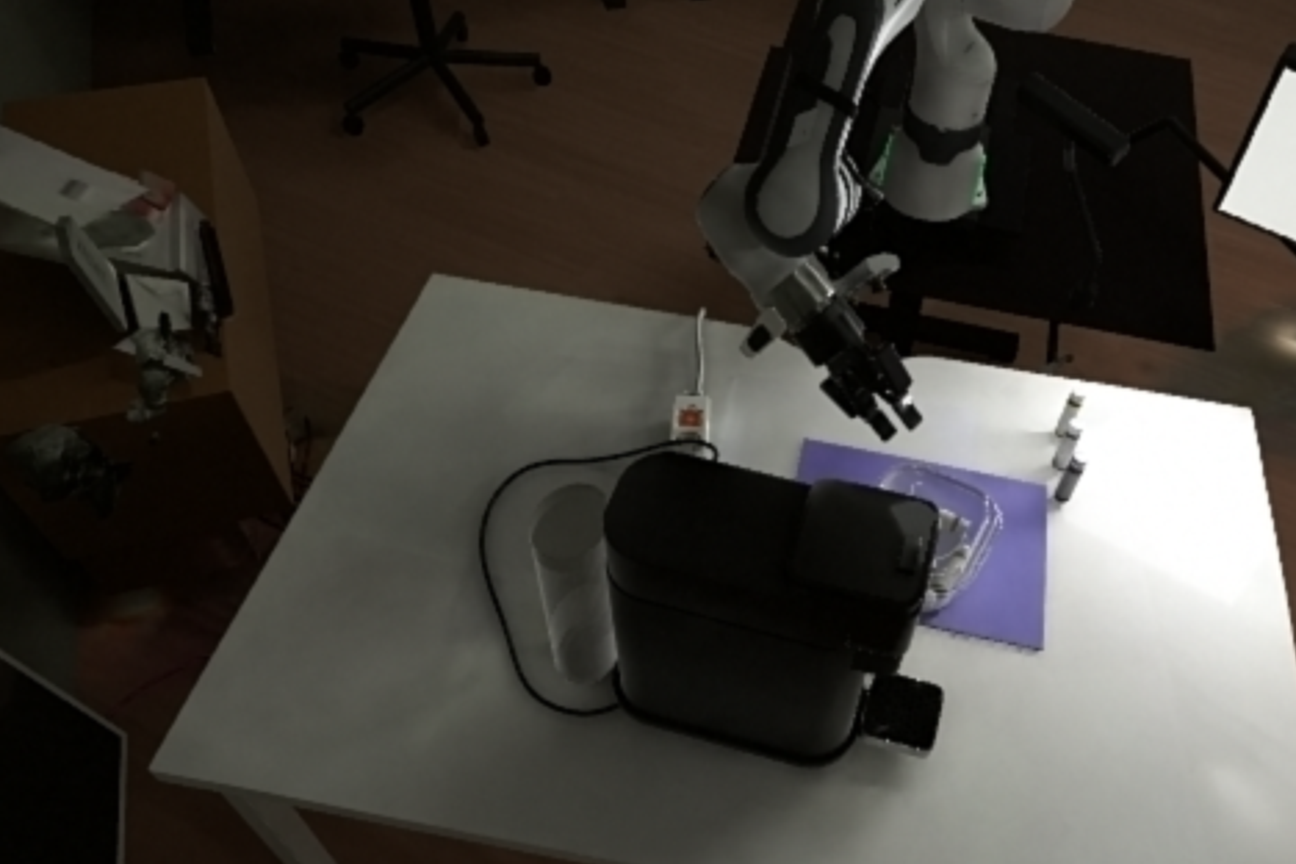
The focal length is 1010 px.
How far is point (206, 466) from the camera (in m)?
1.75
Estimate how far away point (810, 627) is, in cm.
86.3
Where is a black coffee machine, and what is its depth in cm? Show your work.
Pixel: (740, 610)
Edge pixels: (606, 573), (910, 644)
Size in the image = √((910 - 606)² + (644 - 573)²) = 312 px
True size ≈ 27.3 cm
Depth = focal length · true size / size in the image = 1010 · 27.3 / 312 = 88.4 cm
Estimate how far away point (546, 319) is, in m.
1.45
